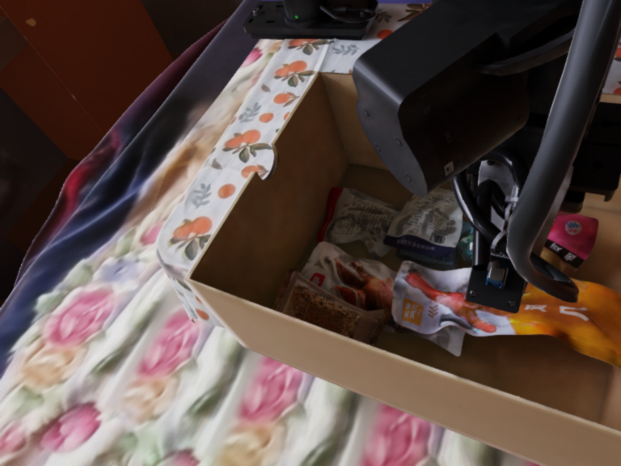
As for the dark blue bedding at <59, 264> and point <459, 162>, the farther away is the dark blue bedding at <59, 264>.
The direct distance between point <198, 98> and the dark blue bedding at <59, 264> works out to 0.494 m.
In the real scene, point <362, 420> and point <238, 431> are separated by 0.176 m, point to point.
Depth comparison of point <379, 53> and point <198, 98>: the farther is point <198, 98>.
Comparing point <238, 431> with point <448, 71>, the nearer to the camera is point <448, 71>.
